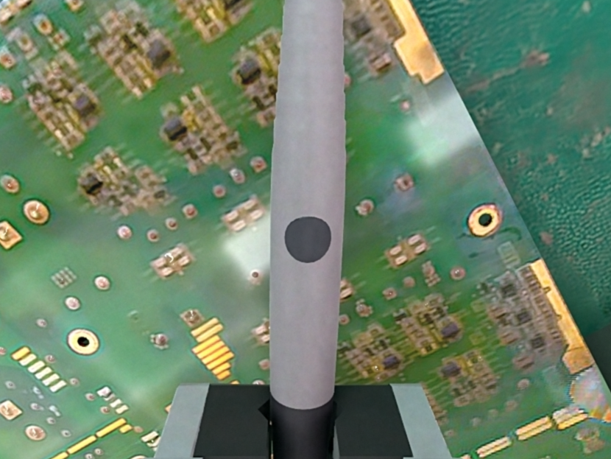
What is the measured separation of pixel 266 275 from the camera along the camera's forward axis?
11.6 cm

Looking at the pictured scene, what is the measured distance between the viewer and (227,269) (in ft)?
0.377

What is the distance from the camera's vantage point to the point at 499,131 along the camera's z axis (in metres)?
0.144

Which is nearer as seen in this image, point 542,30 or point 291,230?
point 291,230

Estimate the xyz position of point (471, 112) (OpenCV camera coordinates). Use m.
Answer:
(0.048, -0.033, 0.142)

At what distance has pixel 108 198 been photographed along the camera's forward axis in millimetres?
108

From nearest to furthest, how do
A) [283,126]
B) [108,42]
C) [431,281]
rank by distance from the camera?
[283,126]
[108,42]
[431,281]

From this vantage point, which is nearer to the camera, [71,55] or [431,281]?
[71,55]

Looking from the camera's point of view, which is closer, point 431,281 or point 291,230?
point 291,230

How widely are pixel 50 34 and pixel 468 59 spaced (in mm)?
104

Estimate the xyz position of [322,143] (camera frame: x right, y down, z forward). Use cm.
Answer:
(0.2, -1.0, 5.5)

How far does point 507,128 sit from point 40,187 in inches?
4.96

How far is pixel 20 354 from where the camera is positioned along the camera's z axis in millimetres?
121

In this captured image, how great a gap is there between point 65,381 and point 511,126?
5.69 inches

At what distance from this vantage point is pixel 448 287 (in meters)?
0.119

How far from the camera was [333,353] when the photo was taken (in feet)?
0.215

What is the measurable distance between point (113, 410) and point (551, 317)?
0.119m

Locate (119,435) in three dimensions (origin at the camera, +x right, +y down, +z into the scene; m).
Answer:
(-0.053, 0.059, 0.131)

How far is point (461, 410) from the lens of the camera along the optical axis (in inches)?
5.21

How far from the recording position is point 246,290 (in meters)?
0.117

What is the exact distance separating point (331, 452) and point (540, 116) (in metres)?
0.116

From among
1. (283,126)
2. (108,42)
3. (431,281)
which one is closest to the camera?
(283,126)

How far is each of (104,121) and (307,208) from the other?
0.216 ft
